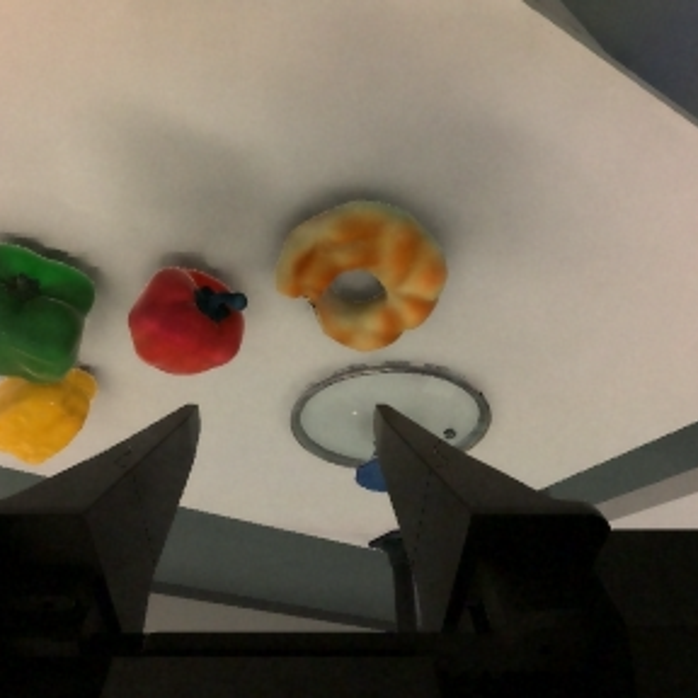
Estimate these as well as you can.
need to line the fingers up with the red bell pepper at pixel x=175, y=311, which way, left or right? Tell me briefly.
Answer:
Pretty sure it's left.
What direction, left or right, puts the gripper in line with the green bell pepper at pixel x=39, y=333? Tell me briefly.
Answer:
My answer: left.
Left or right: which way must the jaws travel to line up with the donut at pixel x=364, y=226? Tell me briefly.
Answer:
The answer is right.
Tell me the gap between the fingertips and the yellow bell pepper at pixel x=47, y=420. Tell me briefly.
Answer:
Roughly 27.1 cm.
In the image from the wrist camera, what shift lines the gripper up on the surface at x=592, y=236? Tell me briefly.
Answer:
Go 16.9 cm to the right and 2.0 cm up.
Say which of the surface at x=522, y=284 and the surface at x=568, y=454 is closer to the gripper's fingertips. Tell me briefly.
Answer:
The closer one is the surface at x=522, y=284.
